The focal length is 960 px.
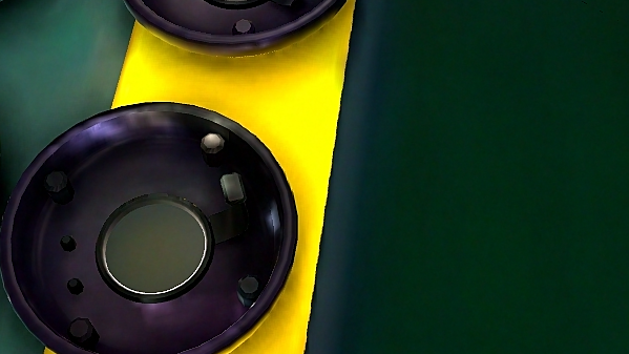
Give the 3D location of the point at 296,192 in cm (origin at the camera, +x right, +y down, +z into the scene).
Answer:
(-0.3, 0.2, 15.1)

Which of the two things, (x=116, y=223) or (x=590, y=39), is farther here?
(x=590, y=39)

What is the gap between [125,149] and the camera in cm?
15.1

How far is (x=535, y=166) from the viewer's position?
15.6cm

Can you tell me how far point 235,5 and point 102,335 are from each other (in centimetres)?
6.2

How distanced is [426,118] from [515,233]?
0.025 meters

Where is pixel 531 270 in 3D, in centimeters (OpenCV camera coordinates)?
(3.3, 1.4, 14.8)

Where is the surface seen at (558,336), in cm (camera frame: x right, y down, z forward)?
(3.6, 2.3, 14.3)

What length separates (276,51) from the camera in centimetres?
16.4

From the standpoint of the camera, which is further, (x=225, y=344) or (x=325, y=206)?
(x=325, y=206)

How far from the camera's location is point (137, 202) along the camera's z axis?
0.147 m

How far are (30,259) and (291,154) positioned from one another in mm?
44

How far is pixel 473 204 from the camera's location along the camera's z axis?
0.153 metres

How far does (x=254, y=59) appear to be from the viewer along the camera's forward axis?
164 millimetres

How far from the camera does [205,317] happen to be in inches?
5.45

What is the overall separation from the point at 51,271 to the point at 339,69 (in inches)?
2.27

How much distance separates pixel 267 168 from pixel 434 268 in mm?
30

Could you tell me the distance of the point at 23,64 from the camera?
6.47 inches

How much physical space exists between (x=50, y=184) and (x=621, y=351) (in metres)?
0.087

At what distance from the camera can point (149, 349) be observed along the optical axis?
0.445 ft
